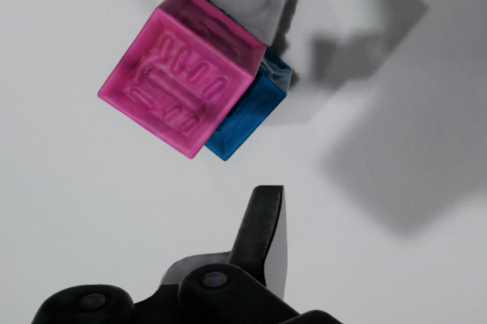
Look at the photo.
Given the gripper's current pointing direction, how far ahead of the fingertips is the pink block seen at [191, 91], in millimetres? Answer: The pink block seen at [191, 91] is 156 mm ahead.
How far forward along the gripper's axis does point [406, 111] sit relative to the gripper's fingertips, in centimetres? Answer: Point [406, 111]: 26.4 cm.
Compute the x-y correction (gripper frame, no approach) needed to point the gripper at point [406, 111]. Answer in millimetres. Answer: The alignment correction needed for point [406, 111] in gripper coordinates is 4 mm to the right and 71 mm down.
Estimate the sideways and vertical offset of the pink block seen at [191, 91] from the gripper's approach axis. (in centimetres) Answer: The alignment correction needed for the pink block seen at [191, 91] in the tool frame is 10.4 cm to the left and 2.4 cm down.
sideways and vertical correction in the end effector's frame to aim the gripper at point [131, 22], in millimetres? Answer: To line the gripper up with point [131, 22] in its own frame, it should move 163 mm to the left and 15 mm down.
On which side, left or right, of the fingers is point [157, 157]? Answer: Left, as far as I can tell.
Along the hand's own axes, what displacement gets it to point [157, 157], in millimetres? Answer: The hand-frame displacement from the fingertips to point [157, 157] is 156 mm to the left, 103 mm down and 260 mm forward.
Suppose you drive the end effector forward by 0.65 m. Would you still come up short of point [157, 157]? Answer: No.
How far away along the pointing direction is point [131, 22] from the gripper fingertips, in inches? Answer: 10.2 in more.
